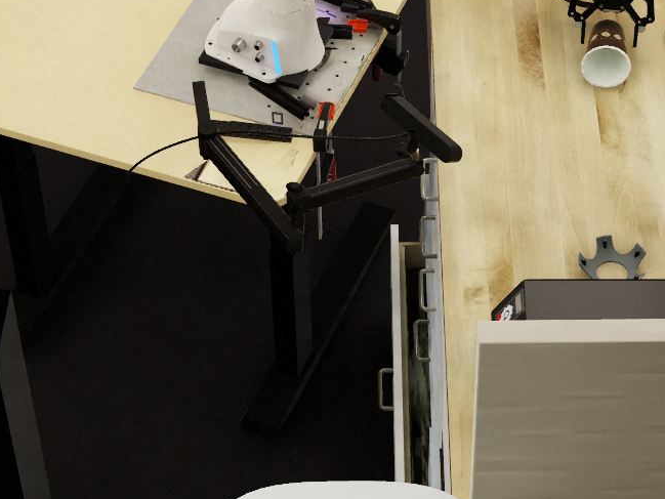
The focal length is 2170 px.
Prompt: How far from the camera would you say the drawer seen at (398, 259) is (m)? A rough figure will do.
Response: about 4.4 m

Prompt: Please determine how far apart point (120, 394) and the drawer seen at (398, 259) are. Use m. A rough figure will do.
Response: about 0.7 m

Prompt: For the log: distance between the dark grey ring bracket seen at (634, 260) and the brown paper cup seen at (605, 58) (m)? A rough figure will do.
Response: about 0.5 m

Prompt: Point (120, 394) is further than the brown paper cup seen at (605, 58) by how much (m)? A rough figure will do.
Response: about 0.6 m

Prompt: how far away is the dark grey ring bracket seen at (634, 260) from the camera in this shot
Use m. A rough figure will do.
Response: about 3.5 m

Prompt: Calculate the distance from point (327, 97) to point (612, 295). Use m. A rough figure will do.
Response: about 0.9 m

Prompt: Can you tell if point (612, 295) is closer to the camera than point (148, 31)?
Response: yes

